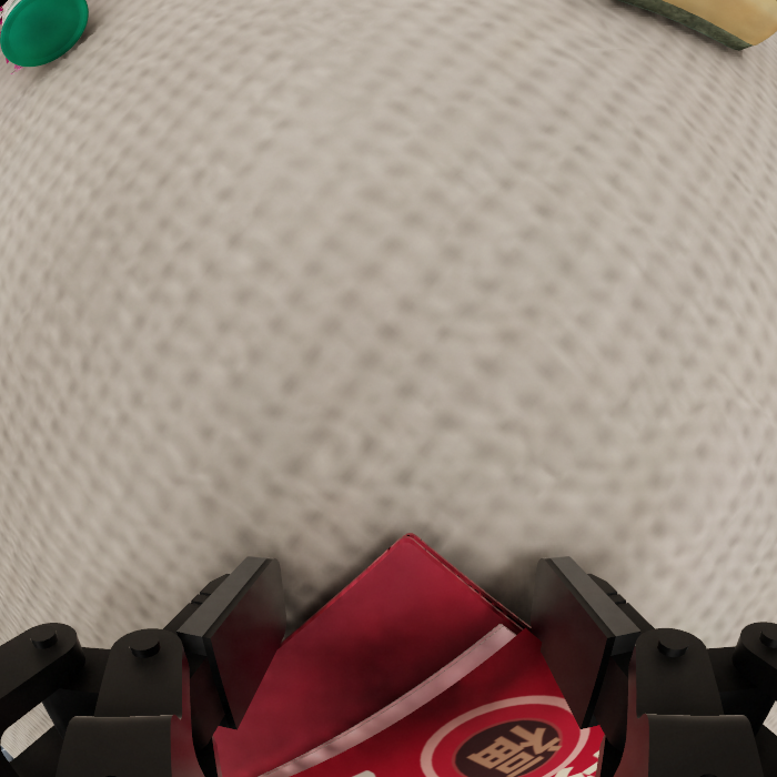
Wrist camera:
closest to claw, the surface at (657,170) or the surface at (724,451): the surface at (724,451)
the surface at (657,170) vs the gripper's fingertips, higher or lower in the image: higher
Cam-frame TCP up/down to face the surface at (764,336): up
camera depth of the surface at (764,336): 8.9 cm
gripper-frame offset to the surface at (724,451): right 9.3 cm, up 3.3 cm, forward 0.8 cm
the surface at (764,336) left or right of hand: right
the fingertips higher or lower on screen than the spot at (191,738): higher
